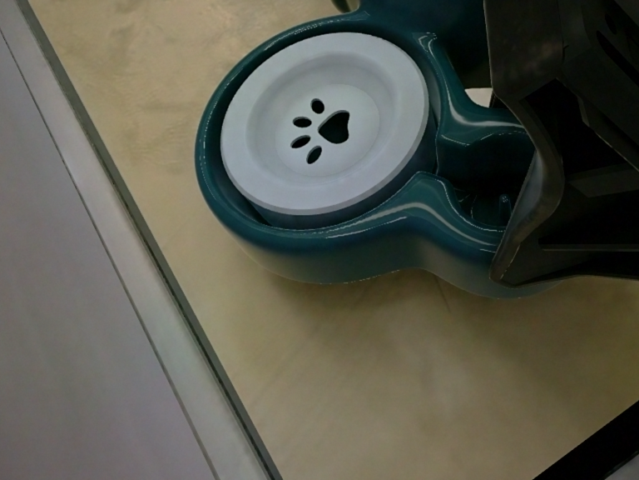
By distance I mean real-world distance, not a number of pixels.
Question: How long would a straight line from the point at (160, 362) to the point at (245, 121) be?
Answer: about 5.9 inches

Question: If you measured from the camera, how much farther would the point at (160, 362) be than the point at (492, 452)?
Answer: about 3.6 inches

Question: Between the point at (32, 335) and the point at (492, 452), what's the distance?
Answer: about 7.3 inches

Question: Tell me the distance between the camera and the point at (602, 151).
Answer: about 4.2 inches

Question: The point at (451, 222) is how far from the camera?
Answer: about 7.7 inches

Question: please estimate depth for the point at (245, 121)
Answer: about 9.7 inches

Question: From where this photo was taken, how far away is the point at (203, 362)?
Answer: about 12.0 inches

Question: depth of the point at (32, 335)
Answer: about 8.8 inches

